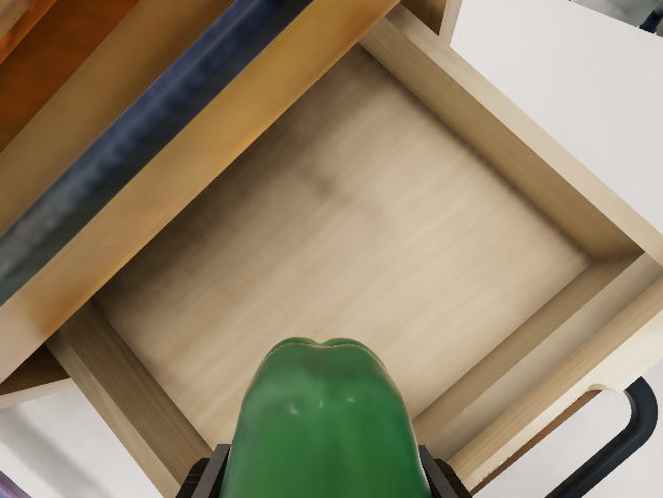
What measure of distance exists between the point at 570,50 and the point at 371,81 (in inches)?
6.83

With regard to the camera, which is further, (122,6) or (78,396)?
(78,396)

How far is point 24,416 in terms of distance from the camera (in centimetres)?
38.8

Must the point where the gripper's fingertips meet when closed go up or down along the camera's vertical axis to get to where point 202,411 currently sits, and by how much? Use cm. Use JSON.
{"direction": "down", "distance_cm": 2.5}

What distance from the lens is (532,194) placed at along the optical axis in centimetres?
28.2

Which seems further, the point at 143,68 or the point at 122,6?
the point at 143,68

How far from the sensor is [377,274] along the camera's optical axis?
0.980 feet

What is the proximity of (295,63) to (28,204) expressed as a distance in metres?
0.115

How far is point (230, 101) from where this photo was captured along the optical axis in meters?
0.177

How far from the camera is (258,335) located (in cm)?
30.3

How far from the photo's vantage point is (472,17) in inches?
14.84

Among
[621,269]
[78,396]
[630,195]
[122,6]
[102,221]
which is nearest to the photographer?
[122,6]

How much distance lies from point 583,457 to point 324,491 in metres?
0.285

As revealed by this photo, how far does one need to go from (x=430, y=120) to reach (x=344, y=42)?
0.111 m

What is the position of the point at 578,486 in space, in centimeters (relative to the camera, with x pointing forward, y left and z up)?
(22.3, -11.6, -11.2)

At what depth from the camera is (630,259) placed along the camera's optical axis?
0.784 feet

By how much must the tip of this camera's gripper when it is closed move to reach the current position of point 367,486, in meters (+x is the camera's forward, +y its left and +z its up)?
(-0.040, -0.015, 0.014)

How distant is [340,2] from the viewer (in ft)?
0.591

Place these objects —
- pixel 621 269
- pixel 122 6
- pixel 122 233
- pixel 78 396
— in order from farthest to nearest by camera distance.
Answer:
1. pixel 78 396
2. pixel 621 269
3. pixel 122 233
4. pixel 122 6

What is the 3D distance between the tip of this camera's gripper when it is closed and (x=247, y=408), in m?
0.052

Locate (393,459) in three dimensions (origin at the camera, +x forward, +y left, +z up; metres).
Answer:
(0.134, -0.018, -0.061)

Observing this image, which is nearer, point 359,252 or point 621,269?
point 621,269

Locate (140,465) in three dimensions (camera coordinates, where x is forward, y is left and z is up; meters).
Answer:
(0.249, 0.106, -0.120)

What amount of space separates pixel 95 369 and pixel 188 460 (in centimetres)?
7.6

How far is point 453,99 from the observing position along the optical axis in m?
0.268

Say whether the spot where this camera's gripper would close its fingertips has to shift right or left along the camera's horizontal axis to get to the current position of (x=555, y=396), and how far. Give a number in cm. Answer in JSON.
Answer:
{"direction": "right", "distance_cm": 10.2}

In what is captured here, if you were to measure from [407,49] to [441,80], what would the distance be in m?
0.027
